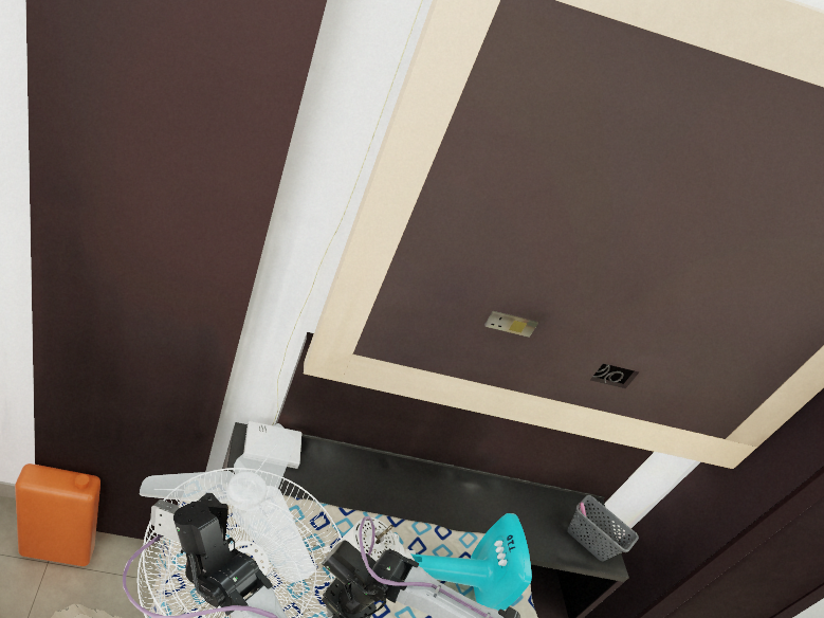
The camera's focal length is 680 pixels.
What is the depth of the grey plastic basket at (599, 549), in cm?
208.6
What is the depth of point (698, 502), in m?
2.13
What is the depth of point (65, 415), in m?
1.96
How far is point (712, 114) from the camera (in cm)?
130.4
